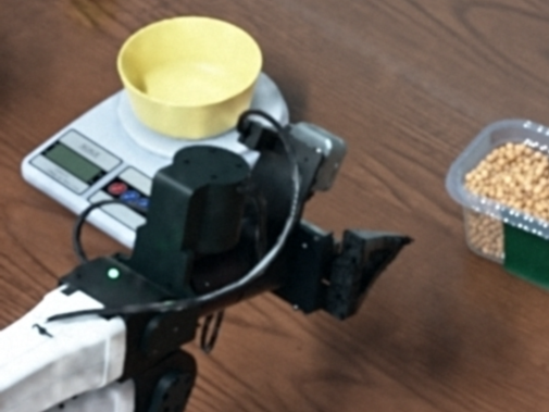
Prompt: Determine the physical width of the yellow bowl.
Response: 0.11 m

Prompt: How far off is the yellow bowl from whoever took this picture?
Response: 2.87 m

